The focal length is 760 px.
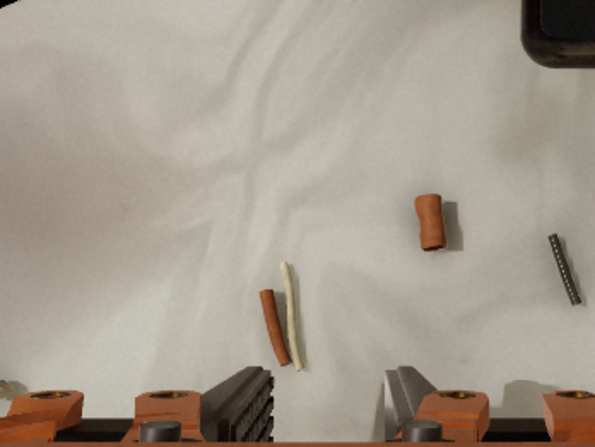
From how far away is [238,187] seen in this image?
0.839 ft

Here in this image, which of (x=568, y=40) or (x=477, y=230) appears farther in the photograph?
(x=477, y=230)

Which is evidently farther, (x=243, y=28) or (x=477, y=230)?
(x=243, y=28)

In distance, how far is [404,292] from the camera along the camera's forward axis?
0.24m

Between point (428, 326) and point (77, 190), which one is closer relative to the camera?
point (428, 326)

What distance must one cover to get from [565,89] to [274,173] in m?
0.10

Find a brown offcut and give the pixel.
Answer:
(269, 297)

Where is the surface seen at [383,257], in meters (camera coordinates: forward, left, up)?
(0.245, -0.028, -0.011)

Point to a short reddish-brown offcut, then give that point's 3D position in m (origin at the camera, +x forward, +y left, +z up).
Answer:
(431, 232), at (0.237, -0.042, -0.003)

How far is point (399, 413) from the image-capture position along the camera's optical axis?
13.7 cm

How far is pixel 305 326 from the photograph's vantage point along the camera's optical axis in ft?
0.79

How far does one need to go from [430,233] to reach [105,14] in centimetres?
14.2

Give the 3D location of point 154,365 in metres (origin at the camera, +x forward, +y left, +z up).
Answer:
(0.241, 0.043, -0.043)

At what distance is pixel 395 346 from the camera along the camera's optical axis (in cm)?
23.7

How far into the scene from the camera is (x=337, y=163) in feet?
0.84

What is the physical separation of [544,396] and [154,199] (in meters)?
0.17

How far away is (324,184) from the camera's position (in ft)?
0.83

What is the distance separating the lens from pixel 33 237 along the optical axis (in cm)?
25.6

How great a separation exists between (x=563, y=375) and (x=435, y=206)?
0.212 ft
